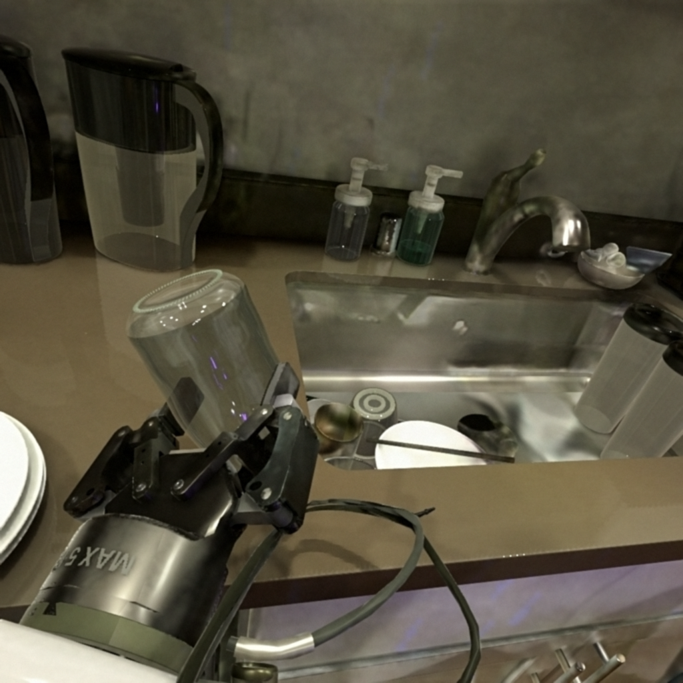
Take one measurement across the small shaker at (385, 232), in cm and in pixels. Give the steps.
Real size ≈ 8.0 cm
Opposite edges: (381, 257), (390, 212)
Apparent size = √((390 - 381)² + (257 - 212)²) = 46 px
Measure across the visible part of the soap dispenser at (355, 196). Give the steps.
Real size ≈ 16.4 cm
Opposite edges: (336, 258), (367, 160)
Apparent size = √((367 - 336)² + (258 - 160)²) = 103 px
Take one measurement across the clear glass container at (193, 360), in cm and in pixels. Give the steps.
Real size ≈ 7.2 cm
Opposite edges: (155, 383), (262, 320)
Apparent size = √((262 - 155)² + (383 - 320)²) = 124 px
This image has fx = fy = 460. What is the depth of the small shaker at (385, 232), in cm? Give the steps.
Depth = focal length · real size / apparent size = 460 · 8.0 / 46 = 80.0 cm
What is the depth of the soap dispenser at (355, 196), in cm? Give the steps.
Depth = focal length · real size / apparent size = 460 · 16.4 / 103 = 73.2 cm
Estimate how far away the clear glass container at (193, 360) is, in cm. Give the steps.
Depth = focal length · real size / apparent size = 460 · 7.2 / 124 = 26.7 cm
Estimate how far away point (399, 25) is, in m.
0.69
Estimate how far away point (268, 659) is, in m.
0.17
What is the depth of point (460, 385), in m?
0.93
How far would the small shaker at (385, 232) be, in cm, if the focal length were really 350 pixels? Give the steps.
Depth = focal length · real size / apparent size = 350 · 8.0 / 46 = 60.9 cm
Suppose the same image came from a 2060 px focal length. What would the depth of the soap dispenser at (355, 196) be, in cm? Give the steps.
Depth = focal length · real size / apparent size = 2060 · 16.4 / 103 = 328.0 cm
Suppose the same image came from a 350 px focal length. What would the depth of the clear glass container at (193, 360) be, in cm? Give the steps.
Depth = focal length · real size / apparent size = 350 · 7.2 / 124 = 20.3 cm
